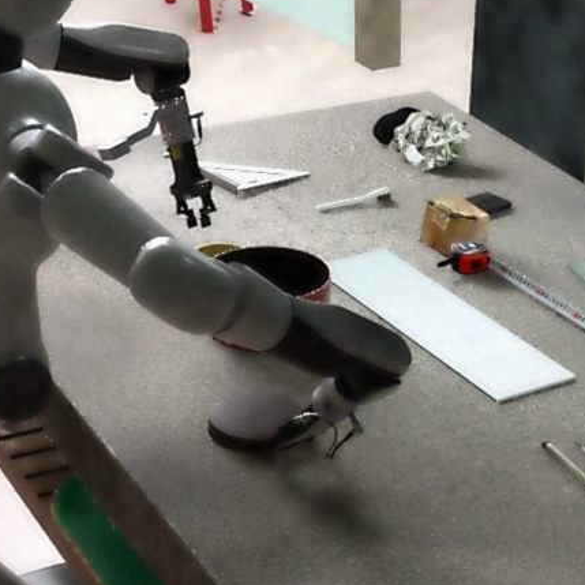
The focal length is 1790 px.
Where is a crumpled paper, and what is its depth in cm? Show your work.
Position in the image: (426, 142)
Opposite edges: (394, 138), (464, 143)
Apparent size = sqrt((464 - 394)^2 + (143 - 138)^2) = 70 px
Real size: about 14.6 cm
Distance = focal length * real size / apparent size = 1790 * 14.6 / 70 = 373.3 cm
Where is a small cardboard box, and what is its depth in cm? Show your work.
Position in the image: (461, 216)
Opposite edges: (422, 223), (487, 231)
Apparent size = sqrt((487 - 422)^2 + (231 - 223)^2) = 65 px
Real size: about 12.3 cm
Distance = focal length * real size / apparent size = 1790 * 12.3 / 65 = 338.7 cm
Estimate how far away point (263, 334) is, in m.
2.195
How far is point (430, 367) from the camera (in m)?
2.830
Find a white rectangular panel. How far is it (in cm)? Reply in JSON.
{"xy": [467, 345], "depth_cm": 288.6}
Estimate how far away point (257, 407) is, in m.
2.663
